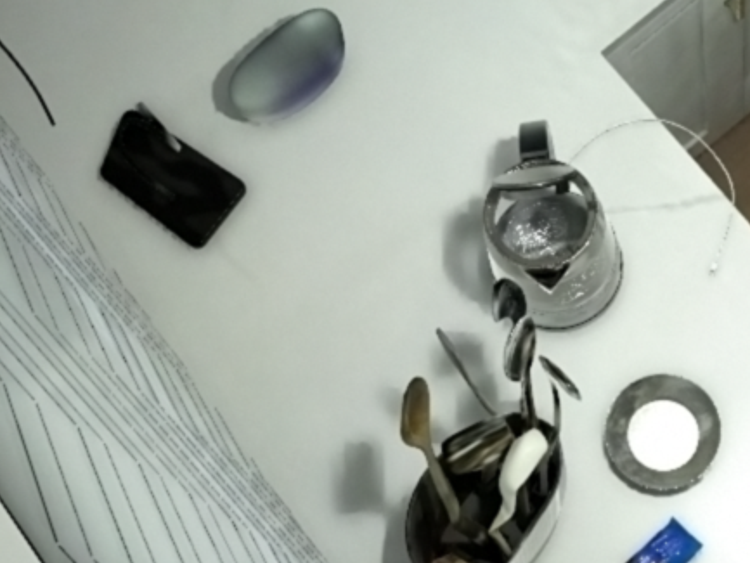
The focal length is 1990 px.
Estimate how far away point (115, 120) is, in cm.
250.9
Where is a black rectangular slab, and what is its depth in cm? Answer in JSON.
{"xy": [193, 210], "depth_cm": 244.2}
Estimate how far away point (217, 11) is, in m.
2.552
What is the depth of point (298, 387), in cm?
237.0
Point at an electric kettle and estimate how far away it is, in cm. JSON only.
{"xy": [529, 243], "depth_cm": 232.9}
